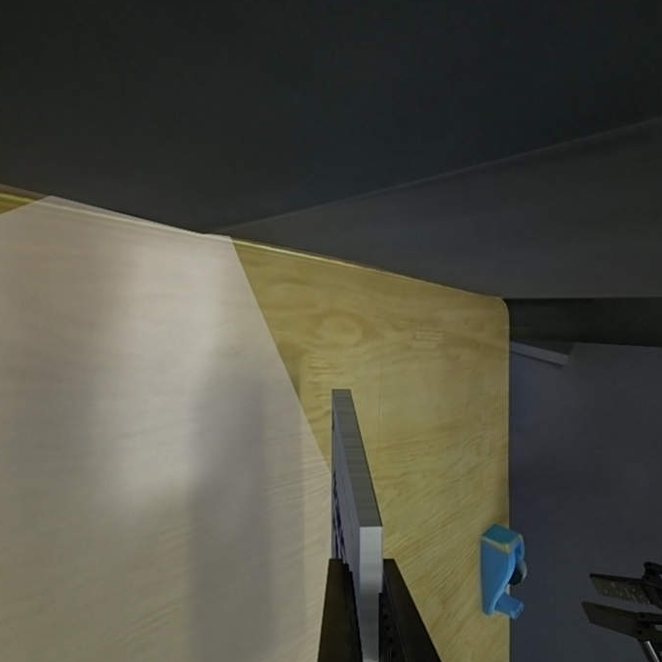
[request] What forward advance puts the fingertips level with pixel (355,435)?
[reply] 0.052 m.
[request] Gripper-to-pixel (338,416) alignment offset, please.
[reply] 0.005 m left / 0.042 m up.
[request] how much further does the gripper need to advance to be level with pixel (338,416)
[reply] 0.076 m.
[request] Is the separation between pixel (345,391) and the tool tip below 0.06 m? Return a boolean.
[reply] False
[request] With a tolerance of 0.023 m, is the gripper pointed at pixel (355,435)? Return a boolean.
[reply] False
